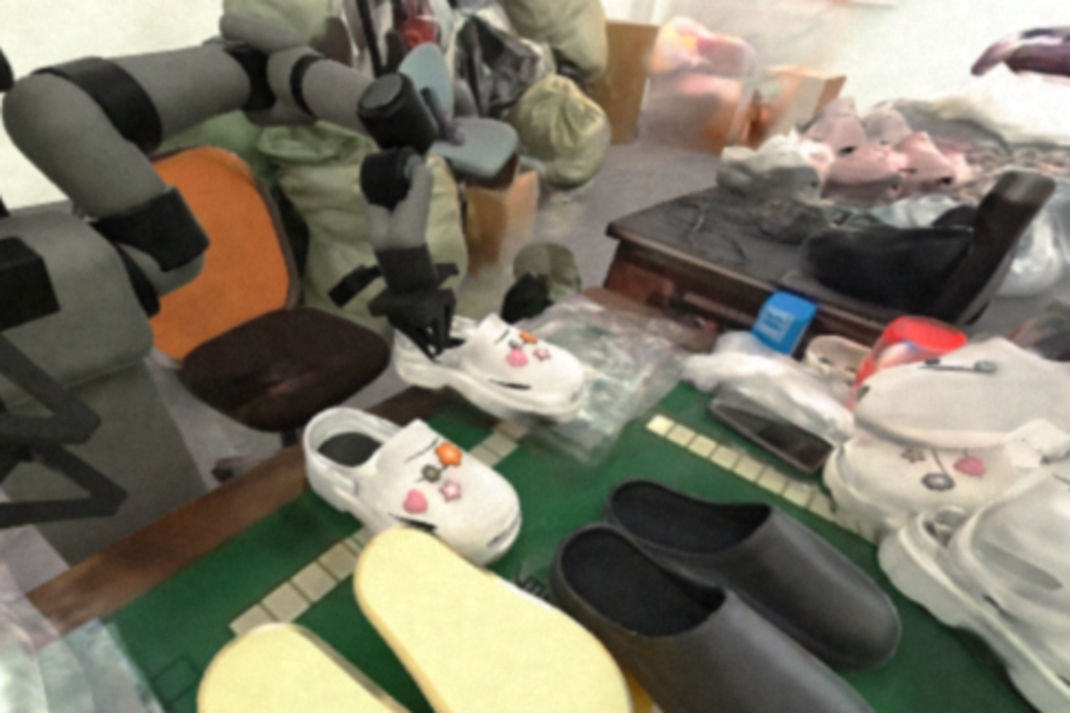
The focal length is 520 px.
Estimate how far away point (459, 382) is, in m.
0.633
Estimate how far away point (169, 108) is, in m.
0.535
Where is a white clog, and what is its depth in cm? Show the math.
Position in the image: (522, 378)
Edge pixels: (475, 403), (506, 322)
Span in pixels = √((506 - 475)² + (403 - 322)²) = 87 px
True span ≈ 10.4 cm
Depth = focal length · true span / span in pixels = 520 · 10.4 / 87 = 62.2 cm
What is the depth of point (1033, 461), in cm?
57.0
